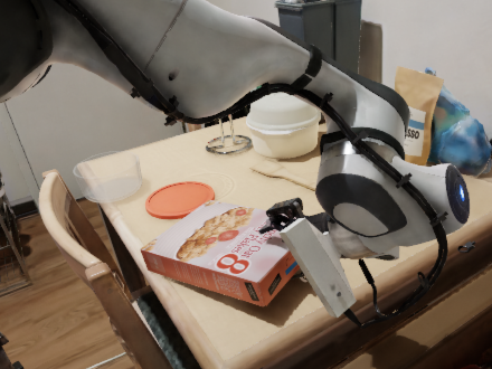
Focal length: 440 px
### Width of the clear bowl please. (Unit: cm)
13.9

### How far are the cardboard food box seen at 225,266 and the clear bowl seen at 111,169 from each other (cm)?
59.0

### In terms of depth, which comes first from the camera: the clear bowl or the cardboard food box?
cardboard food box

